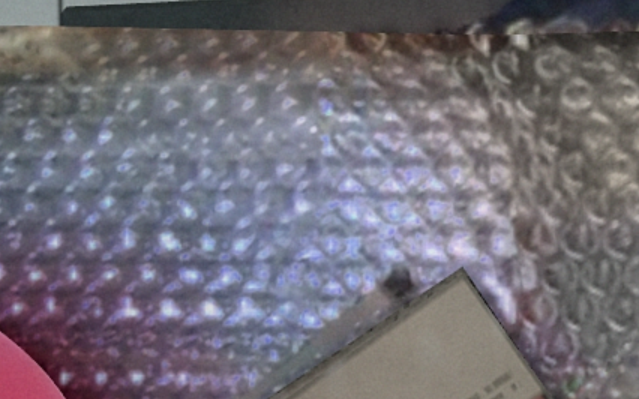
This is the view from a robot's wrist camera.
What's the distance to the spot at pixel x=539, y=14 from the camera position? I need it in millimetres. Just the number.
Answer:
345
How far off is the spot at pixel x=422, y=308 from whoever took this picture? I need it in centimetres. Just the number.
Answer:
33.1
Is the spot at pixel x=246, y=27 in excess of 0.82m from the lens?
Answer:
No.
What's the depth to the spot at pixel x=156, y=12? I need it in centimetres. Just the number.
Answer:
36.9
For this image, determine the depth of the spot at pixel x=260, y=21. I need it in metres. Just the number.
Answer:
0.362
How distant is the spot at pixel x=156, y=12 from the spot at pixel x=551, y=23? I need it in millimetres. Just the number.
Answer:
116
